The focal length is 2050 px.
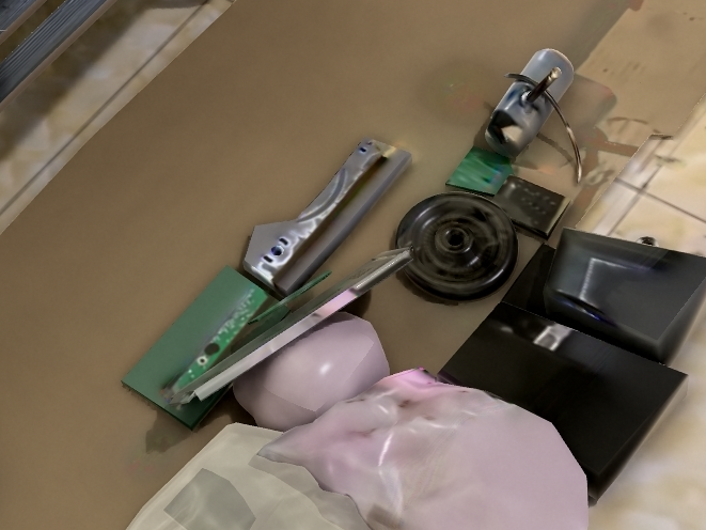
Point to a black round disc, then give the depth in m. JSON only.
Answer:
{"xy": [451, 240], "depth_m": 1.817}

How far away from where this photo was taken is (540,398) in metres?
1.671

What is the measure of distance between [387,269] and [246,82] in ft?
1.104

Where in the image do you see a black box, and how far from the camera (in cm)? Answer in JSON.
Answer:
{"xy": [605, 308], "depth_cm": 170.0}

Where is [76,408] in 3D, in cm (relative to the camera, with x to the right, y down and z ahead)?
(-23.8, 12.3, 176.6)

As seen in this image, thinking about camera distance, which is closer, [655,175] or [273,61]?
[655,175]

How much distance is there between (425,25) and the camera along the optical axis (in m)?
1.987

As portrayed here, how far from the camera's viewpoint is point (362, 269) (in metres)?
1.789

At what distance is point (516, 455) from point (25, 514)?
16.37 inches

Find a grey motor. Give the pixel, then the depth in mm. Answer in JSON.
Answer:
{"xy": [543, 73], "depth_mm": 1872}

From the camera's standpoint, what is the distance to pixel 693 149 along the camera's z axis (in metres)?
1.864

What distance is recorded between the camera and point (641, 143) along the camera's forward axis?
1.868 meters

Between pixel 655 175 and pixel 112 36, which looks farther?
pixel 112 36

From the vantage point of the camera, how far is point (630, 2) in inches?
77.72

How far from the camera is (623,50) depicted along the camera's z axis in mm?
1938

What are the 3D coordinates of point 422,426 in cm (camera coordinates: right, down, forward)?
(5.6, 12.9, 164.1)

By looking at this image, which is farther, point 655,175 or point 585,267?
point 655,175

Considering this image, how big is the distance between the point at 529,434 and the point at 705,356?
193mm

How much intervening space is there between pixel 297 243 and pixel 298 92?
0.633ft

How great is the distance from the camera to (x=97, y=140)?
194.7 cm
